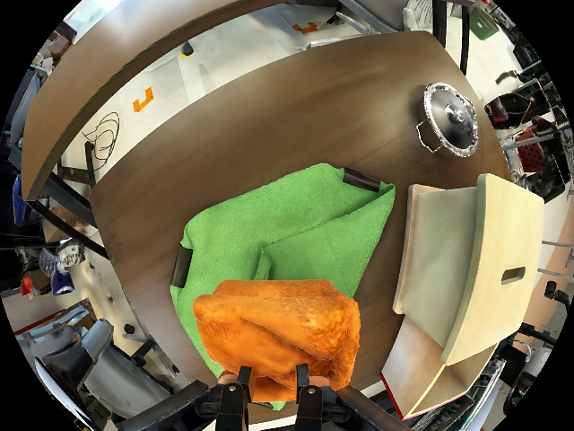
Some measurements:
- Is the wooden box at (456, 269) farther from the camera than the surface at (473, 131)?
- no
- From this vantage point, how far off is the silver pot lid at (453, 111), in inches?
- ~6.6 in
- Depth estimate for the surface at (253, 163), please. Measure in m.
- ~0.201 m
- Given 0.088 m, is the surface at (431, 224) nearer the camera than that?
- no
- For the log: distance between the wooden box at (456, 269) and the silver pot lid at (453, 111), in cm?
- ~18.6 cm
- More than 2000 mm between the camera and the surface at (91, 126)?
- no
